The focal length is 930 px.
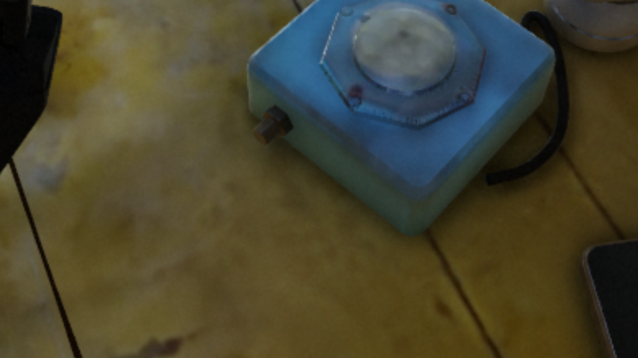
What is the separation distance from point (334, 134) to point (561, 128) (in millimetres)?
110

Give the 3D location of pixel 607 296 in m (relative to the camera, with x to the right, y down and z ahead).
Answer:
(0.120, 0.049, 0.376)

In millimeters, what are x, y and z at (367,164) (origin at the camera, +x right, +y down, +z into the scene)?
(20, -6, 381)

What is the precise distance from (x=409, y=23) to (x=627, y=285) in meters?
0.145

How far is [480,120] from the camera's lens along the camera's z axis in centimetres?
38.6

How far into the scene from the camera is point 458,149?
0.379 metres

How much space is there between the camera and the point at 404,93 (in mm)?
386

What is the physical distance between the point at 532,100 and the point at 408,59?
66 millimetres

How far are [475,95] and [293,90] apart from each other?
77 millimetres

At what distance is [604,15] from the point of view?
428 millimetres

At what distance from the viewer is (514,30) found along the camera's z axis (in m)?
0.409

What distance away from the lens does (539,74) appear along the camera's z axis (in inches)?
15.75

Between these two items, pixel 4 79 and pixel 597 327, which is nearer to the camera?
pixel 4 79

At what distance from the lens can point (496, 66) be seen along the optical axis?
39.9 centimetres

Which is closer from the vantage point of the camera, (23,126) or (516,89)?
(23,126)

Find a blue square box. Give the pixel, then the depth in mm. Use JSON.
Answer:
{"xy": [360, 71], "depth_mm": 391}

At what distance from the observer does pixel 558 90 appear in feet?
1.417

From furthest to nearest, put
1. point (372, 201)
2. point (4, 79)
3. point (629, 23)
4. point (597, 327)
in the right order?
point (629, 23) → point (372, 201) → point (597, 327) → point (4, 79)
